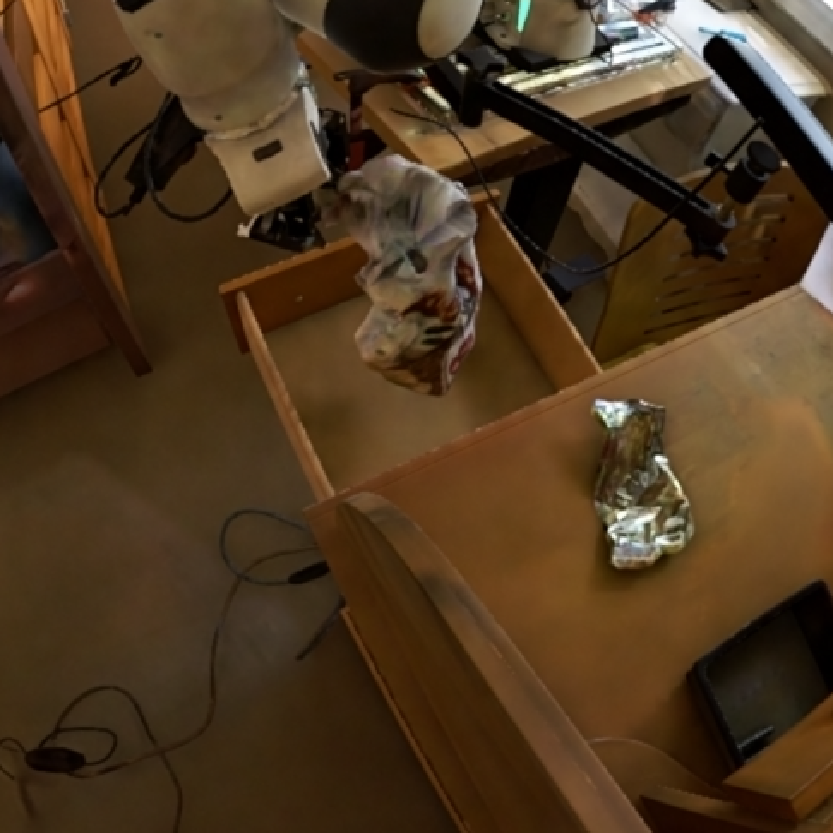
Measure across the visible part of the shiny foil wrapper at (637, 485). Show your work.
True size ≈ 15.3 cm
Endpoints: (618, 402), (655, 560)
Apparent size = √((655 − 618)² + (560 − 402)²) = 162 px
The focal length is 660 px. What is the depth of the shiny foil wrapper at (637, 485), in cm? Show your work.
Depth = focal length × true size / apparent size = 660 × 15.3 / 162 = 62.3 cm
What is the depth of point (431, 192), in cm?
55.1
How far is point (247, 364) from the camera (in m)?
1.46
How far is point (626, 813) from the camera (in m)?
0.19
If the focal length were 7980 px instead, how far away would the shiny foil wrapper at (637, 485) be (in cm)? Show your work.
Depth = focal length × true size / apparent size = 7980 × 15.3 / 162 = 753.7 cm
